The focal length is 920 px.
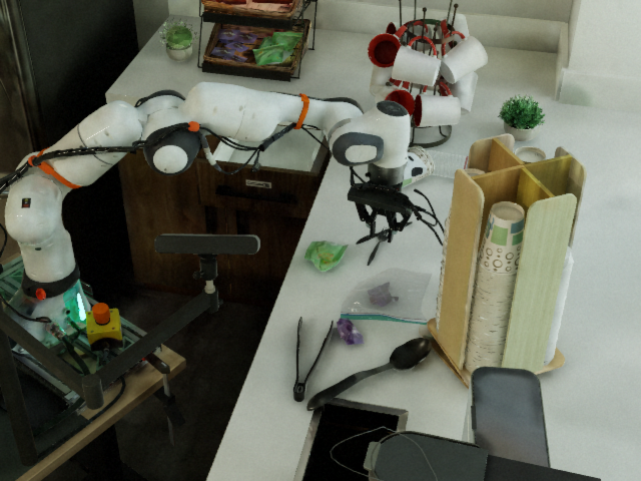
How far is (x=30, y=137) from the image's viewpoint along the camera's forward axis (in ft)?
8.725

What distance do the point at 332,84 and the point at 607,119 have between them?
0.836 meters

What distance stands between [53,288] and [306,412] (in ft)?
2.159

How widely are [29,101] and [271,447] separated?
1.367 metres

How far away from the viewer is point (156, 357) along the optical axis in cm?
204.0

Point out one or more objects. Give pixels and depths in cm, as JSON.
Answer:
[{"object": "clear zip bag", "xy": [378, 298], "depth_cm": 202.1}, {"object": "wooden cup dispenser", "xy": [532, 322], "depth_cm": 176.2}, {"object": "black serving spoon", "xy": [400, 357], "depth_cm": 192.7}, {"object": "small potted plant", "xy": [523, 113], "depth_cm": 254.4}]

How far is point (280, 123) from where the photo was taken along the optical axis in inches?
108.27

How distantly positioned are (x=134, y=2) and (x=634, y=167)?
1832 millimetres

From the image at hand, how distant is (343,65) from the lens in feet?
9.760

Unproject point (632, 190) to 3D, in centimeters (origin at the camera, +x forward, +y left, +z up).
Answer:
(243.0, -82.3, 13.1)

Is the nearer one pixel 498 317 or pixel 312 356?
pixel 498 317

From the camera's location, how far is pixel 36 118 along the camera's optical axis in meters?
2.648

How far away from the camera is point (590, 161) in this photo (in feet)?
8.329

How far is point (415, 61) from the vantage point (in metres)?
2.383

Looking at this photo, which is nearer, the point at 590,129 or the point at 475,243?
the point at 475,243

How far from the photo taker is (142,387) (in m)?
2.047

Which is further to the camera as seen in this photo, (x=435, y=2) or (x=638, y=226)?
(x=435, y=2)

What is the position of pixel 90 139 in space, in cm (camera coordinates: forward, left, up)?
(185.6, 46.3, 20.3)
